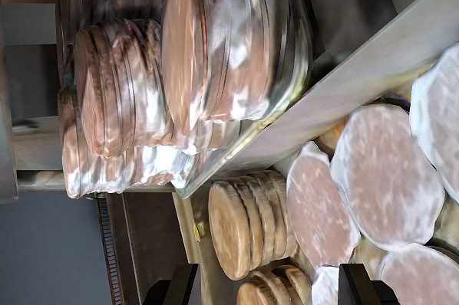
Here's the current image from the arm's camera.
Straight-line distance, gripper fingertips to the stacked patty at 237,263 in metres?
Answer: 0.349 m
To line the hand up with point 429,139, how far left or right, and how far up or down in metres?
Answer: 0.107 m right; 0.004 m up
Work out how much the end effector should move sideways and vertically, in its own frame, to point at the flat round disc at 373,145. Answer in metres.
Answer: 0.083 m right; 0.013 m down
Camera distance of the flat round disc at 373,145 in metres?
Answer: 0.365 m
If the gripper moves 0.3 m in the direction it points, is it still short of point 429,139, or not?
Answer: no
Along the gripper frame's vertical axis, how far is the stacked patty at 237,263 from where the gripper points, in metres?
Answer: 0.161 m down
